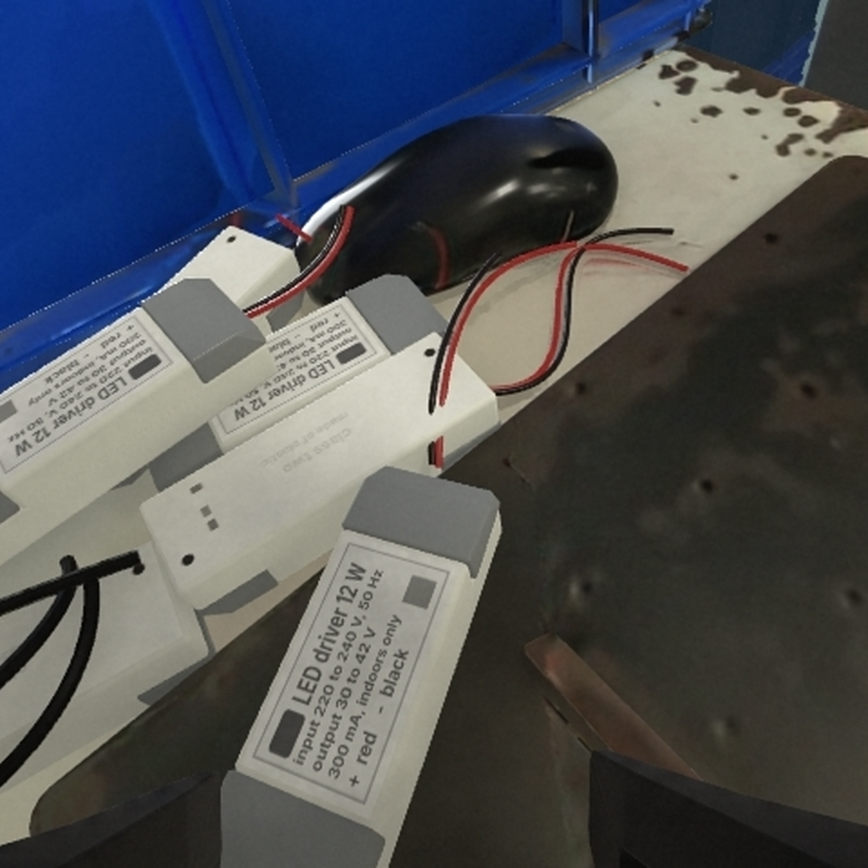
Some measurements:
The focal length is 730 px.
In the camera on the hand, the driver box seen at (331, 333) is how much up or down from the gripper center line (m)? Answer in a sentence.
I'd say 0.073 meters up.

Quick one: lateral offset from the jaws to the driver box seen at (331, 333) (m)? Tell me briefly.
Close to 0.020 meters to the left.

How far must the end effector move forward until its tips are level with the driver box seen at (331, 333) (m)? Tell me briefly.
About 0.109 meters.

Is it an upward or downward move in the gripper's image to point at the upturned driver box seen at (261, 536)? Tell me briefly.
Up, in its own frame.

